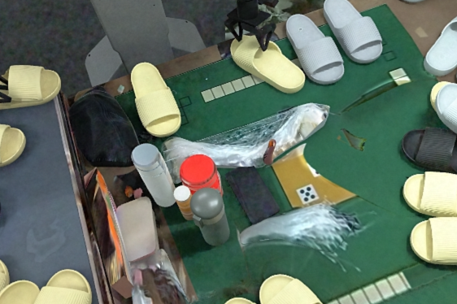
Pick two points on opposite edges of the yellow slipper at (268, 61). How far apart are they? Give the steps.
True size ≈ 10.6 cm
Edges: (259, 78), (277, 46)
Apparent size = sqrt((277 - 259)^2 + (78 - 46)^2) = 37 px
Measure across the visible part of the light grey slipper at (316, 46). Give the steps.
True size ≈ 10.9 cm
Edges: (297, 56), (332, 39)
Apparent size = sqrt((332 - 297)^2 + (56 - 39)^2) = 39 px
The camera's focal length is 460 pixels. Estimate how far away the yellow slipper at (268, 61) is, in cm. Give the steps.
Depth = focal length * true size / apparent size = 460 * 10.6 / 37 = 131.8 cm
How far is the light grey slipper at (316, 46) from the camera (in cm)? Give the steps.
Depth = focal length * true size / apparent size = 460 * 10.9 / 39 = 128.6 cm
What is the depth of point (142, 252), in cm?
103.3
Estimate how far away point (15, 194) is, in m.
1.072
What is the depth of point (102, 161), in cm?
118.3
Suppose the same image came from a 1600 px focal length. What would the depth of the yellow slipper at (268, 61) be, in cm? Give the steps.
Depth = focal length * true size / apparent size = 1600 * 10.6 / 37 = 458.4 cm
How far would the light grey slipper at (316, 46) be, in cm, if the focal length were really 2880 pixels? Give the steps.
Depth = focal length * true size / apparent size = 2880 * 10.9 / 39 = 804.9 cm
